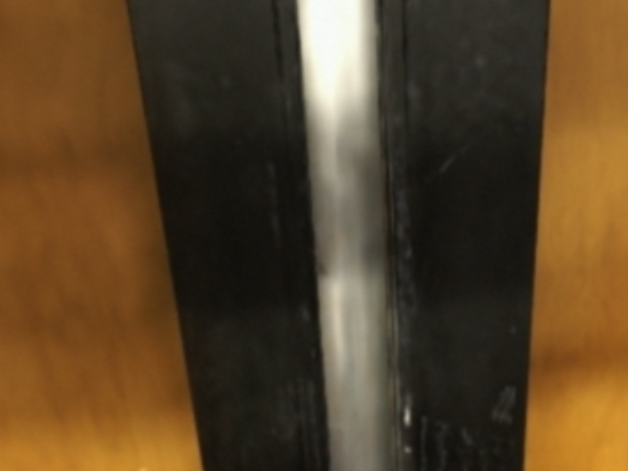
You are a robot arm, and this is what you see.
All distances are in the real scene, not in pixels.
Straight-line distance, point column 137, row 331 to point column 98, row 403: 27 mm.
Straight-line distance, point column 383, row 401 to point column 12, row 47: 112 mm.
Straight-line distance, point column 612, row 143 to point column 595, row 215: 19 mm.
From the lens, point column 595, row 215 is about 246 mm away.
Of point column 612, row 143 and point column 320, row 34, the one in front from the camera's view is point column 320, row 34.
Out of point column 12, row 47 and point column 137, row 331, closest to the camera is point column 12, row 47.
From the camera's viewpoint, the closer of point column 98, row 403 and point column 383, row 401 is point column 383, row 401.
